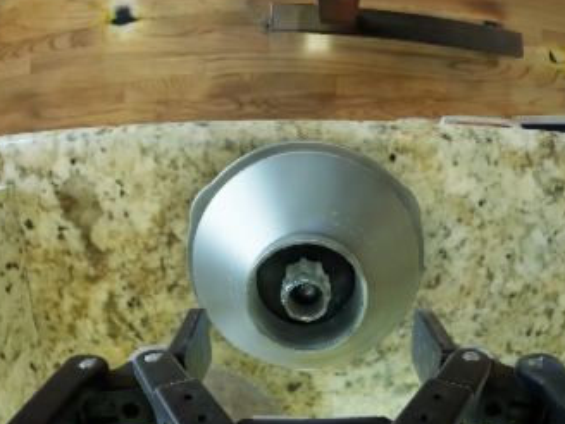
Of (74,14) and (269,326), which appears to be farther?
(74,14)

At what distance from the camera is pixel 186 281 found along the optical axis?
0.290m

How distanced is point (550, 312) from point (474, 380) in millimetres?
235

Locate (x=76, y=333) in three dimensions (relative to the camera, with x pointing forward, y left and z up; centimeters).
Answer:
(30.3, 15.4, -8.9)

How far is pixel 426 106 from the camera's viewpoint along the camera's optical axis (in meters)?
1.133

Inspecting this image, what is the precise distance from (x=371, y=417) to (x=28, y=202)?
0.284 meters

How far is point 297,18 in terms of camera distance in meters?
1.025

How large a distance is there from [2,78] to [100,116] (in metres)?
0.389

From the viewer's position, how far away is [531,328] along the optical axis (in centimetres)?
28.4

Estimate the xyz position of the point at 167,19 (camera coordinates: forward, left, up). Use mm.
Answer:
(1127, 316, 523)

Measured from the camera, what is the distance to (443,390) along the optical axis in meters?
0.091

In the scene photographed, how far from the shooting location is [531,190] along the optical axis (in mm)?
267

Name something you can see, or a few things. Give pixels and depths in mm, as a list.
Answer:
- silver conical appliance component (335, 233): 205 mm

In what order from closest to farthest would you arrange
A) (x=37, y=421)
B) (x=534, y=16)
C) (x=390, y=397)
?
(x=37, y=421) < (x=390, y=397) < (x=534, y=16)

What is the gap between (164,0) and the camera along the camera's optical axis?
1117 mm

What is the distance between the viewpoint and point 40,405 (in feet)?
0.296

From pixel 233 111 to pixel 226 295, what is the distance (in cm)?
99.4

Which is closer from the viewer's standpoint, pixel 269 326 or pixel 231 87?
pixel 269 326
